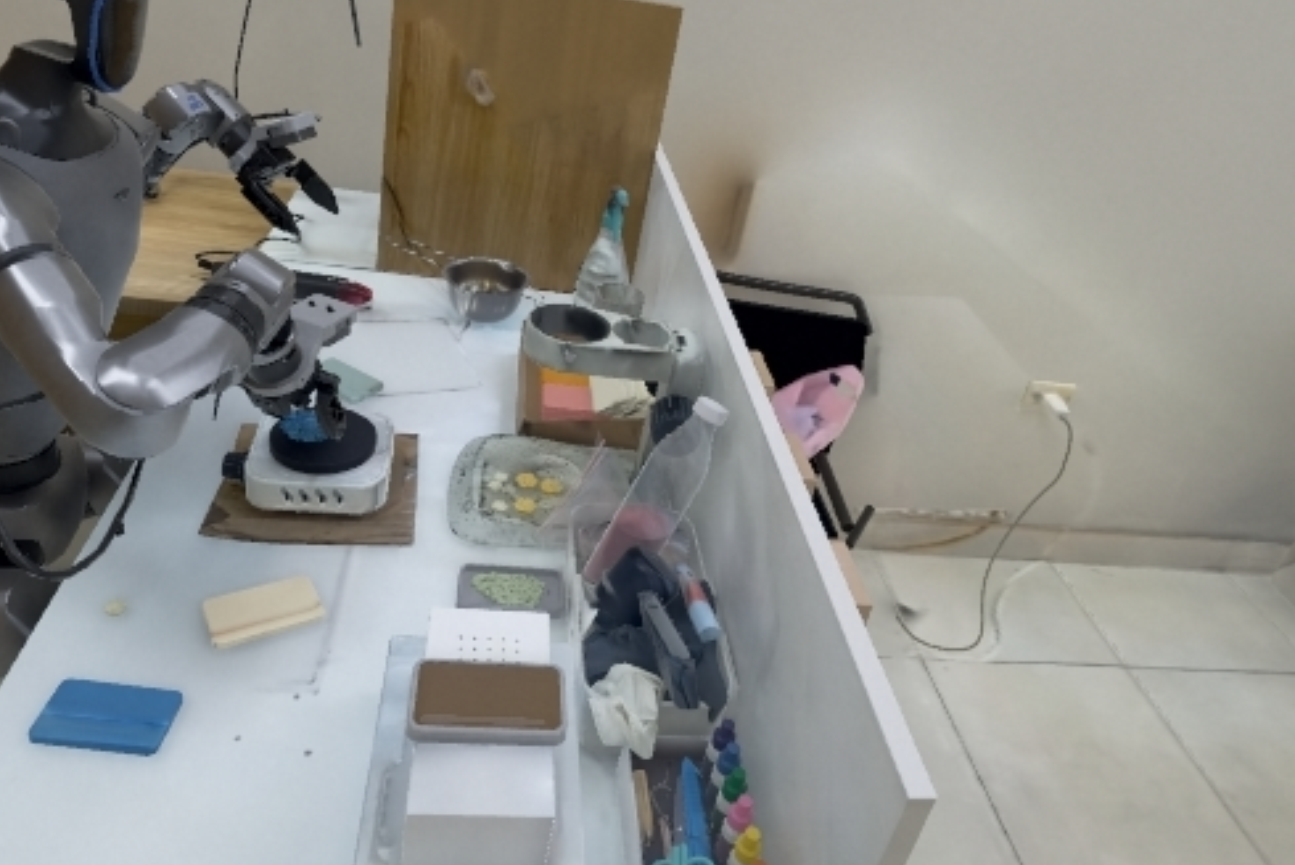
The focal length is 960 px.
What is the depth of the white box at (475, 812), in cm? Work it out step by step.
Real size ~ 8.4 cm
Opposite edges: (407, 810), (554, 816)
Apparent size = sqrt((554 - 407)**2 + (816 - 810)**2) = 147 px
Distance from the camera = focal length * real size / apparent size = 960 * 8.4 / 147 = 54.9 cm
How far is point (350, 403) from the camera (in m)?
1.138
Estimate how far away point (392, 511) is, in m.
0.974
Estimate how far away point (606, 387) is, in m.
1.184
